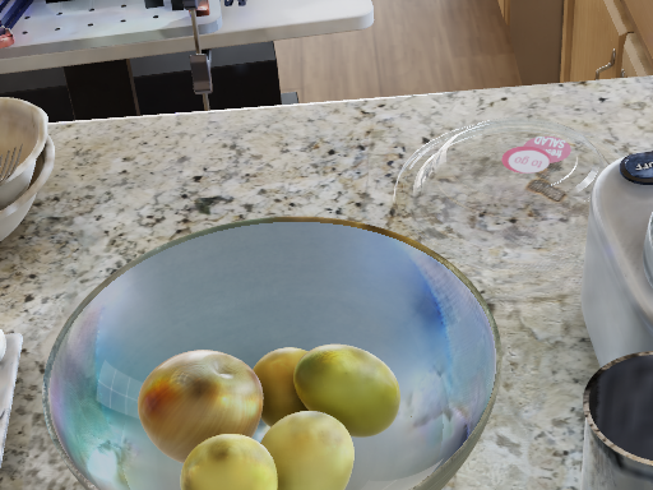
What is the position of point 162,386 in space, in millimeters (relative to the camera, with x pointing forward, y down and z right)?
(794, 91, -106)

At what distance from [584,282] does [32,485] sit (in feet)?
1.373

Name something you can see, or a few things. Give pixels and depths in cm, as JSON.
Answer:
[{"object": "lemon", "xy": [342, 396], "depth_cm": 80.1}, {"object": "reddish fruit", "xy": [177, 425], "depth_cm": 78.7}]

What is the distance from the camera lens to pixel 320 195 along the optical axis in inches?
43.20

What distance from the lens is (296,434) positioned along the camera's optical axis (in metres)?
0.783

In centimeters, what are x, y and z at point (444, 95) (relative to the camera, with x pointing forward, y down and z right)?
(121.6, -14.8, 11.7)

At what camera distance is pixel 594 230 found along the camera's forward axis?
84.7 centimetres

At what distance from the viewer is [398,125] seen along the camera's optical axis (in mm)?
1178

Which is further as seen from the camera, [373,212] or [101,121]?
[101,121]

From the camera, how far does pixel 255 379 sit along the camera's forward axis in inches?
32.28

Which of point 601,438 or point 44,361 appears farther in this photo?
point 44,361

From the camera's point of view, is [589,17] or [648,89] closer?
[648,89]

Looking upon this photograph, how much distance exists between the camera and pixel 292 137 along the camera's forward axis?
117.6 centimetres

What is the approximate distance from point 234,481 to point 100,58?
800mm

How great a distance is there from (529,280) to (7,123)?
1.630 ft

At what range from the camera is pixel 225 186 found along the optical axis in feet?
3.671

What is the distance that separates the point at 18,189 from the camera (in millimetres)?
1034

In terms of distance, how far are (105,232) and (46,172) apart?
0.073 metres
